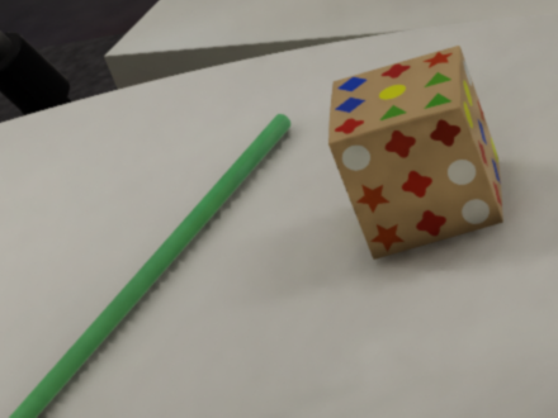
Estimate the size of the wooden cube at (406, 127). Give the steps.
True span ≈ 7.3 cm
Endpoints: (388, 66), (439, 240)
Apparent span = √((439 − 388)² + (240 − 66)²) = 181 px
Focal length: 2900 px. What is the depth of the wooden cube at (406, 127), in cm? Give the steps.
Depth = focal length × true span ÷ apparent span = 2900 × 7.3 ÷ 181 = 117.0 cm
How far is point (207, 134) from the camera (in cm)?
127.4
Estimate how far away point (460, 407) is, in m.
1.012
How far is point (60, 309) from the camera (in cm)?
117.5
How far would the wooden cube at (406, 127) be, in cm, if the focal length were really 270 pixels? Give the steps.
Depth = focal length × true span ÷ apparent span = 270 × 7.3 ÷ 181 = 10.9 cm
